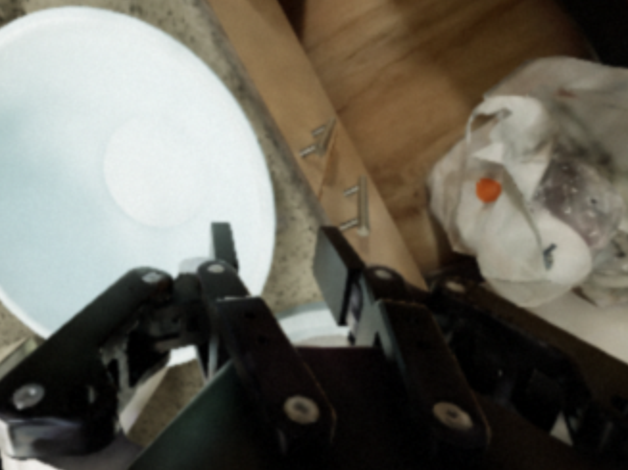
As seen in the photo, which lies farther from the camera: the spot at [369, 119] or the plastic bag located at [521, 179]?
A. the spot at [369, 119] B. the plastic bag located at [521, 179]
A
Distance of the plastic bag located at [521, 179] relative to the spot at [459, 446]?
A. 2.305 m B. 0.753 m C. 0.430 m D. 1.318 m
B
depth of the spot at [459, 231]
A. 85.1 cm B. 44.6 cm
A
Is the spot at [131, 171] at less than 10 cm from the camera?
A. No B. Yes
A
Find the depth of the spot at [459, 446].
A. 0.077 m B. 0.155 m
A
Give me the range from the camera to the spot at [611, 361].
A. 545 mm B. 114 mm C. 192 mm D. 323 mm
B
